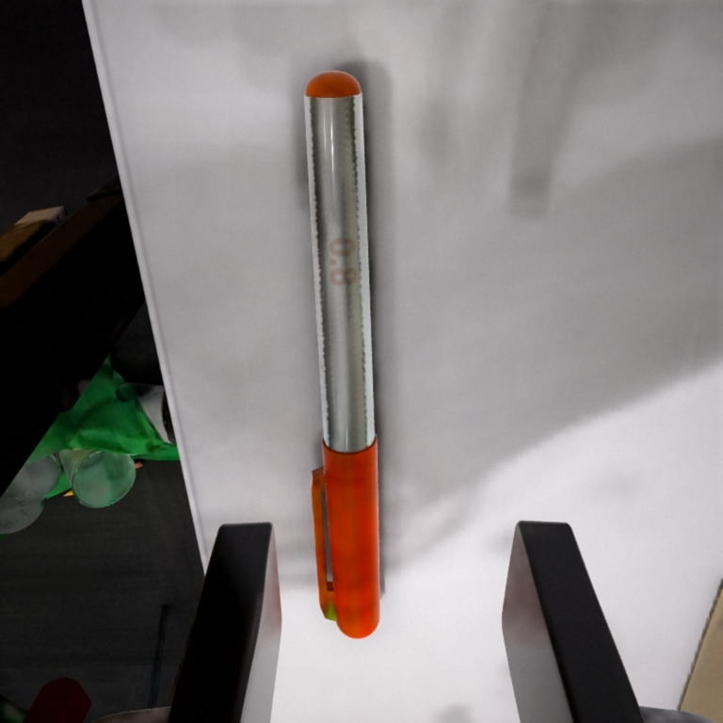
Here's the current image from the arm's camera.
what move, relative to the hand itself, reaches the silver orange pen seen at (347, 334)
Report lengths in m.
0.007m left, 0.012m up and 0.049m forward
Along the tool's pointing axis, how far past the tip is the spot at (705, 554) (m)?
0.057m
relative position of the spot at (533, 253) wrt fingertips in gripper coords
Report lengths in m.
0.030m right, 0.025m up and 0.059m forward
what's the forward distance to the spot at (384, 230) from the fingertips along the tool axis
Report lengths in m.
0.060m
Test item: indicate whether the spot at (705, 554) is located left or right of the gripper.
right
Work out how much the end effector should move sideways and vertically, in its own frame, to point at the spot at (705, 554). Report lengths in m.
0.084m right and 0.057m down
